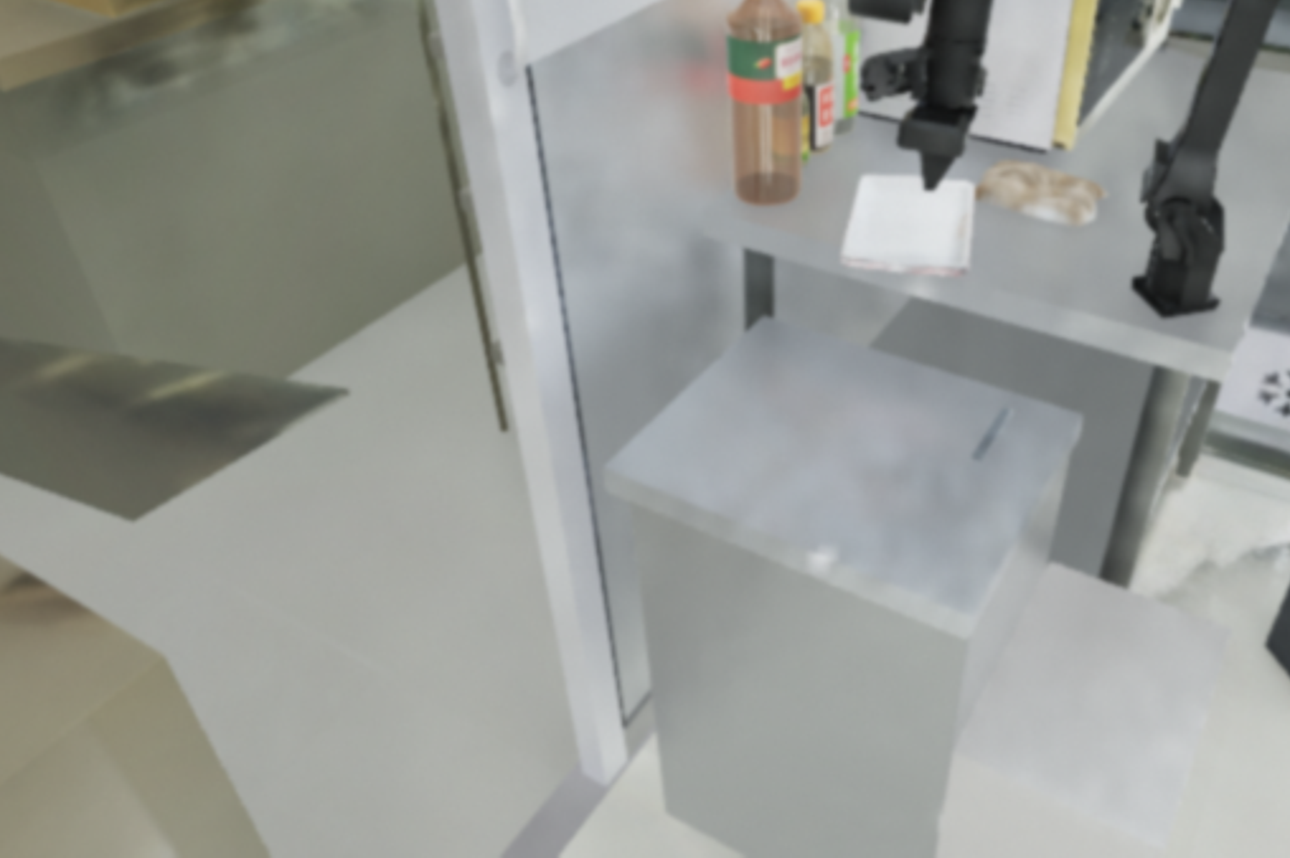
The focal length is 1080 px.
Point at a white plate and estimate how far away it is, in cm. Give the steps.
Position in the image: (905, 227)
Opposite edges: (851, 216), (972, 226)
Size in the image = √((972 - 851)² + (226 - 216)²) = 121 px
Actual size ≈ 13.5 cm
Depth = focal length · actual size / size in the image = 1080 · 13.5 / 121 = 120.5 cm
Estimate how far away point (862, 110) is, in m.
1.454
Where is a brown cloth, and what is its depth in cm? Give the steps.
Position in the image: (1060, 199)
Opposite edges: (983, 174), (1093, 208)
Size in the image = √((1093 - 983)² + (208 - 174)²) = 115 px
Actual size ≈ 14.1 cm
Depth = focal length · actual size / size in the image = 1080 · 14.1 / 115 = 132.4 cm
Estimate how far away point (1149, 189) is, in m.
1.013
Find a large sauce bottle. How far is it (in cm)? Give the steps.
Position in the image: (770, 102)
Opposite edges: (729, 99), (801, 99)
Size in the image = 801 - 729 = 72 px
Actual size ≈ 8.1 cm
Depth = focal length · actual size / size in the image = 1080 · 8.1 / 72 = 121.5 cm
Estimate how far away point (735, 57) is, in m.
1.179
